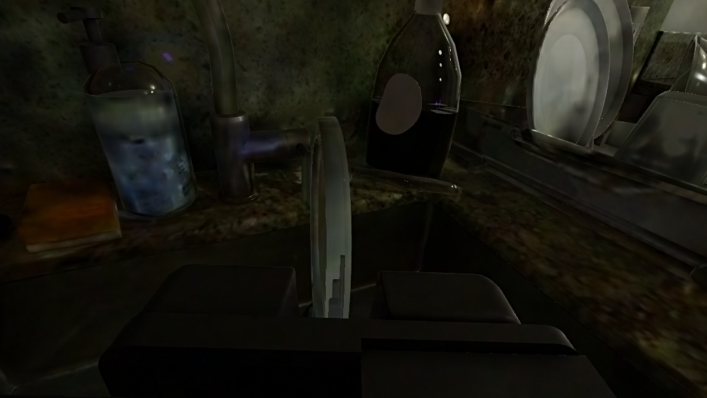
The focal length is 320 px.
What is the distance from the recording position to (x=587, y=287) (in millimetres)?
305

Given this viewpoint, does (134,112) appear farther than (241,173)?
No

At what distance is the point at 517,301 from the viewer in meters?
0.353

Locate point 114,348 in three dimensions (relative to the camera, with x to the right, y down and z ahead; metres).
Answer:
(-0.028, 0.017, 0.037)

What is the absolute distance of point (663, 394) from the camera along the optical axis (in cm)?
24.1

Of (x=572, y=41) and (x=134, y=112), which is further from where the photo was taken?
(x=572, y=41)

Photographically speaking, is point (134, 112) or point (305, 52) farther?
point (305, 52)

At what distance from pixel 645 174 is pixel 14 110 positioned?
660 mm

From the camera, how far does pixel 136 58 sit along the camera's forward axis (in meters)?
0.375

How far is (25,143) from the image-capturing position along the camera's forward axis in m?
0.370

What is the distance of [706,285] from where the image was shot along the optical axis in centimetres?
31.1

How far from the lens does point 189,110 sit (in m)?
0.424

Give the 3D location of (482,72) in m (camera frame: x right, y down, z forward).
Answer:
(0.240, -0.234, 0.597)

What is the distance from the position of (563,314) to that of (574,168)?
16.8 cm

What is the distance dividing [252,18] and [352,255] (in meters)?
0.334

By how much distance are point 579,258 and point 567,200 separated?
73 millimetres

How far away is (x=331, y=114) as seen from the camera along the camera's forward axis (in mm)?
511
